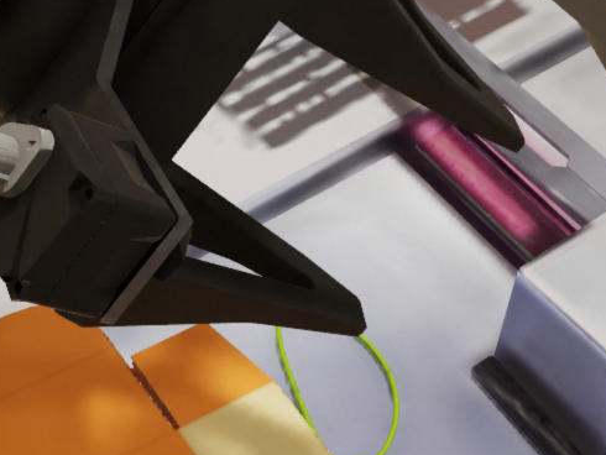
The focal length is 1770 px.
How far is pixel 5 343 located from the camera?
0.47 metres

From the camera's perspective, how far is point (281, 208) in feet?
1.88

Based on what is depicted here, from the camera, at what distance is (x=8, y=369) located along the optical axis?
46.7 cm

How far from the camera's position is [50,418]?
45.9 cm

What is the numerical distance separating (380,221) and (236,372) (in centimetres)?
12.1

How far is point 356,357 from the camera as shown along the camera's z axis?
0.54 metres

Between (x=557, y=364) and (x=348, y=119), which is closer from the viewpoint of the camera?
(x=557, y=364)

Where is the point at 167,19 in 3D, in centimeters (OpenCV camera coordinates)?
(-2.7, -4.1, 34.9)

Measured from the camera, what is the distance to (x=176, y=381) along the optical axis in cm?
47.1

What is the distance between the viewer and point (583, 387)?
51.6 centimetres

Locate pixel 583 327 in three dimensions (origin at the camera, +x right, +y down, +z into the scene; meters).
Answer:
(0.080, 0.029, 0.506)

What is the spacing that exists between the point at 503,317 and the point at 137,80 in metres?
0.23

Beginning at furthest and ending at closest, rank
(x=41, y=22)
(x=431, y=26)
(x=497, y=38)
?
(x=497, y=38)
(x=431, y=26)
(x=41, y=22)

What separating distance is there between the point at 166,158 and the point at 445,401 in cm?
20.1

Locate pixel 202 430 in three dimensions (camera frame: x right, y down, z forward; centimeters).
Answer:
(-2.6, 5.3, 46.2)

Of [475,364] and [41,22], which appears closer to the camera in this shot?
[41,22]

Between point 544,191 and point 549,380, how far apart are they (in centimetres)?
6.0

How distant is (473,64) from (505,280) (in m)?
0.07

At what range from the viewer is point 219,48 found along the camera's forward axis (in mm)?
353

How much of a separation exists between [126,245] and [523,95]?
300 millimetres

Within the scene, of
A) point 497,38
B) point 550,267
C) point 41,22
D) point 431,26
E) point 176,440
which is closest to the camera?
point 41,22

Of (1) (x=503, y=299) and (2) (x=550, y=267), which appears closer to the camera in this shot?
(2) (x=550, y=267)

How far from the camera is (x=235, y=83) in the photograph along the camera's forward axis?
1.930 ft
